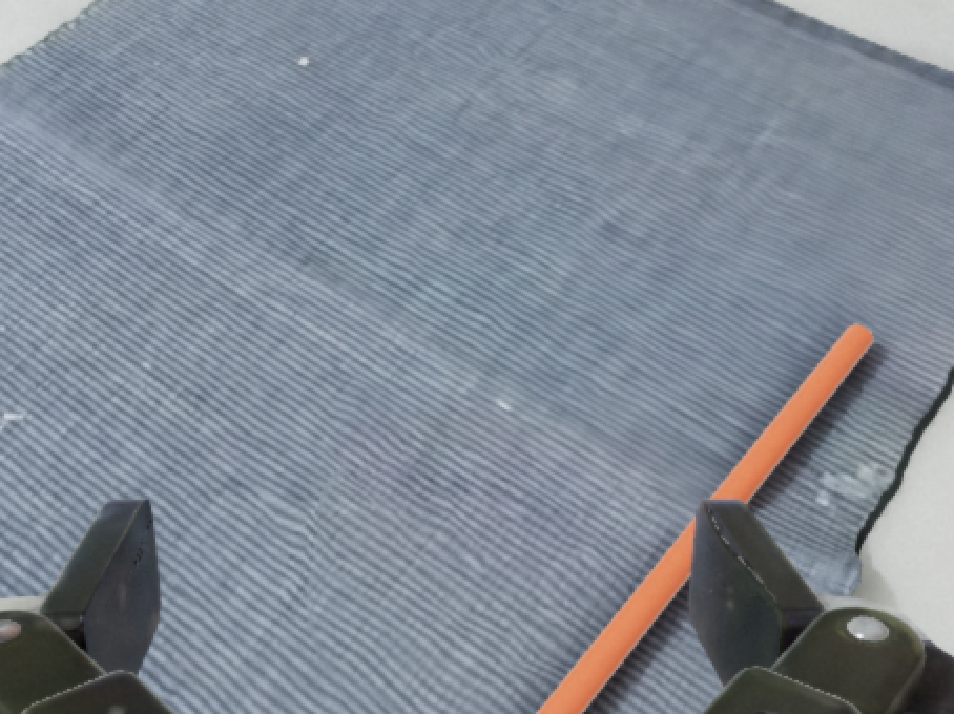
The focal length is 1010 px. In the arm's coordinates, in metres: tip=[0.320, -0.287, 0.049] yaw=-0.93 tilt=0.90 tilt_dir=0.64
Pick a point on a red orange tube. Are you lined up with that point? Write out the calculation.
Red orange tube: at (665, 572)
Where the gripper would land if it went straight down: (417, 671)
Offset right in the image ≈ 0.063 m
Offset up in the image ≈ 0.023 m
Image right, in the arm's axes = (cos(yaw), sin(yaw)) = (cos(-0.93), sin(-0.93)) = (0.598, -0.802)
Image up, in the arm's axes = (-sin(yaw), cos(yaw)) = (0.802, 0.598)
Move = offset right * image right + offset up * image up = 0.063 * (0.598, -0.802) + 0.023 * (0.802, 0.598) = (0.056, -0.037) m
New position = tip + move = (0.320, -0.287) + (0.056, -0.037) = (0.376, -0.324) m
Length of the move = sqrt(0.056^2 + (-0.037)^2) = 0.067 m
Lined up (within 0.02 m)? 0.067 >= 0.02, so no
